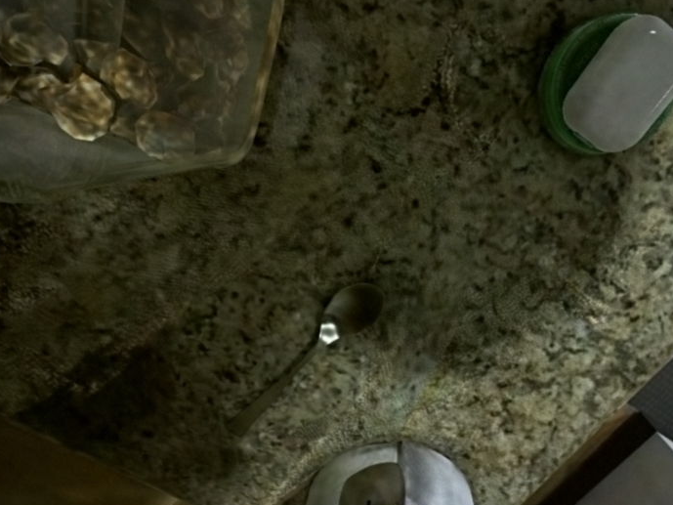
the white rounded case seen at (x=634, y=89) or the metal spoon seen at (x=347, y=321) farther away: The metal spoon
estimated 3D distance, the white rounded case seen at (x=634, y=89) to the metal spoon seen at (x=347, y=321): 21 cm
est. distance the spot at pixel (x=643, y=214) to the spot at pixel (x=420, y=253): 14 cm
3D dist the spot at pixel (x=324, y=57) to the spot at pixel (x=347, y=212): 9 cm
the spot at pixel (x=86, y=210) depth from viewpoint: 26 cm
depth of the spot at pixel (x=430, y=234): 23 cm
